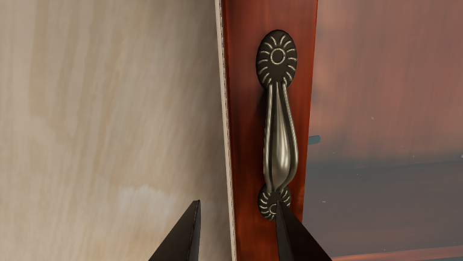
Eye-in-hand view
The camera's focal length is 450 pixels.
- Would you say the surface at x=302, y=81 is left or right of the gripper?
- Right
- Is it an upward or downward move in the gripper's image to point at the surface at x=302, y=81?
- Up
- fingertips to the surface at x=242, y=223, forward component along the gripper's pointing direction only, in centimetres?
- 2.7 cm
- How far forward of the tool tip is the surface at x=240, y=233, along the tool axis, in centimetres?
- 2.8 cm
- Q: Based on the wrist camera image, which vertical direction must the end effector shift to point directly at the surface at x=240, y=233?
- Down
- How far must the end effector move forward until its tips are level with the surface at x=302, y=81, in centimetres?
- 1.9 cm
